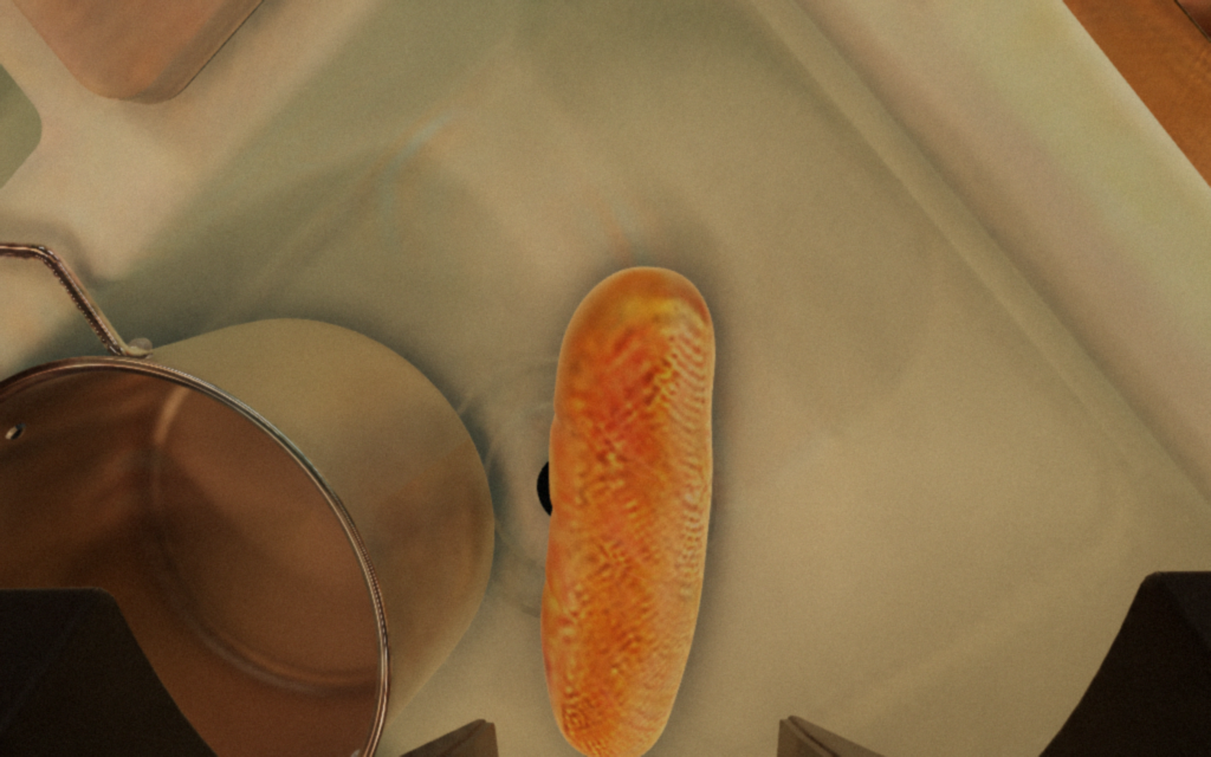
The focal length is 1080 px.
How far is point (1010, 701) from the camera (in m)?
0.197
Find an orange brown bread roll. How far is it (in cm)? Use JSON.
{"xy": [607, 646], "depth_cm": 21.2}
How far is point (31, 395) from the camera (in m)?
0.193
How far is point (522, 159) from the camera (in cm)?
22.6
